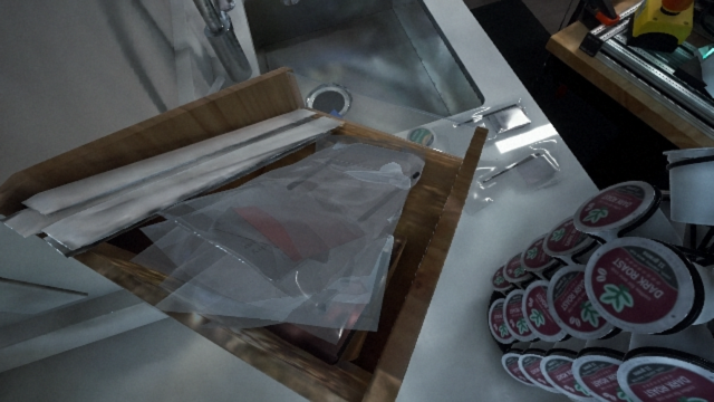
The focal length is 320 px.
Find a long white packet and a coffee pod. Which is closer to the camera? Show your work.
Long white packet: pixel (66, 201), depth ≈ 13.1 cm
Coffee pod: pixel (618, 207), depth ≈ 21.6 cm
Comparison: 13.1 < 21.6
Answer: long white packet
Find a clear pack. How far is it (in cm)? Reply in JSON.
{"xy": [353, 303], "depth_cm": 10.0}
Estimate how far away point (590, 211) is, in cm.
23.4
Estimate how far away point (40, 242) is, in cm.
28.7
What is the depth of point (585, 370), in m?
0.238
